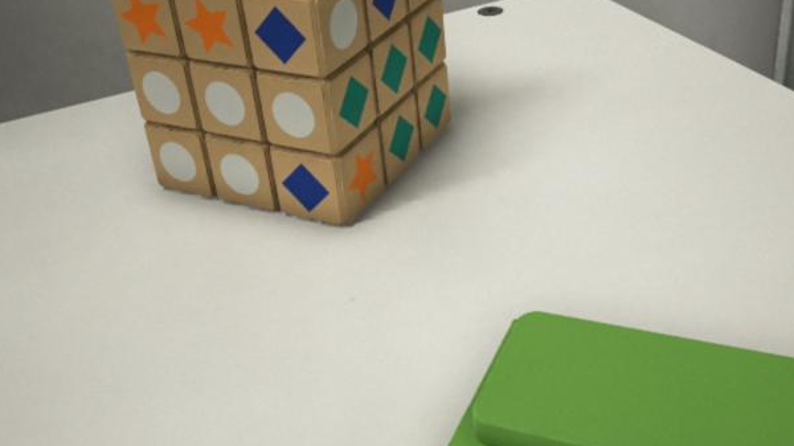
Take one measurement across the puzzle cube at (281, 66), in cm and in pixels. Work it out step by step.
Real size ~ 7.7 cm
Edge pixels: (132, 78), (445, 54)
Size in the image = sqrt((445 - 132)**2 + (78 - 54)**2) = 314 px
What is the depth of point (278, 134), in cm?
22.3
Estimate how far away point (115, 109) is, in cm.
29.5
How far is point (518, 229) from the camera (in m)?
0.223
